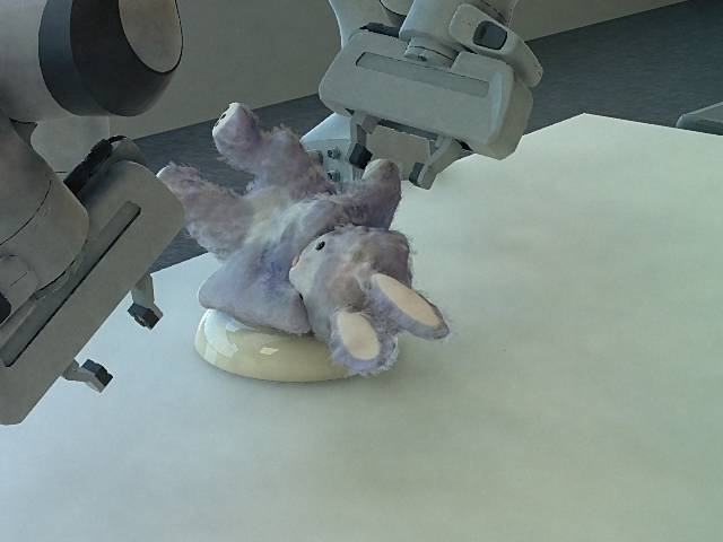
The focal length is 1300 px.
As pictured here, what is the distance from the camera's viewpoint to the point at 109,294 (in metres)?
0.906

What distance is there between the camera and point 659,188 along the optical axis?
1.645 m

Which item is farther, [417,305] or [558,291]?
[558,291]

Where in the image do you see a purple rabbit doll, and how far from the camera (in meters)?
(311,281), 1.048 meters

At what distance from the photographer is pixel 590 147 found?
6.020 feet

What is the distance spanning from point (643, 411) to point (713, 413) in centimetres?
5.6

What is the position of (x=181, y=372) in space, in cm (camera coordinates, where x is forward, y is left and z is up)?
(109.5, 15.2, -8.5)

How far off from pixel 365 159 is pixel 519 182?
528 mm

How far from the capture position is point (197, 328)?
1.186m

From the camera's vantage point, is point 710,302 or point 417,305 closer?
point 417,305

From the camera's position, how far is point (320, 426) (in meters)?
1.004

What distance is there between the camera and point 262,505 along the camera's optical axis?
890 millimetres

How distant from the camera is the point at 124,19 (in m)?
0.770

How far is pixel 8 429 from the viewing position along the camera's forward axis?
3.250 ft

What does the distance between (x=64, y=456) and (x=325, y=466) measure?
0.629 feet

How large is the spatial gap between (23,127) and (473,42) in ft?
1.402

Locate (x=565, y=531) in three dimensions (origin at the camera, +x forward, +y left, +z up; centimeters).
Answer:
(86.5, -13.6, -17.3)

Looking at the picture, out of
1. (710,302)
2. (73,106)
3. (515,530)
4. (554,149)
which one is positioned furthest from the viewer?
(554,149)
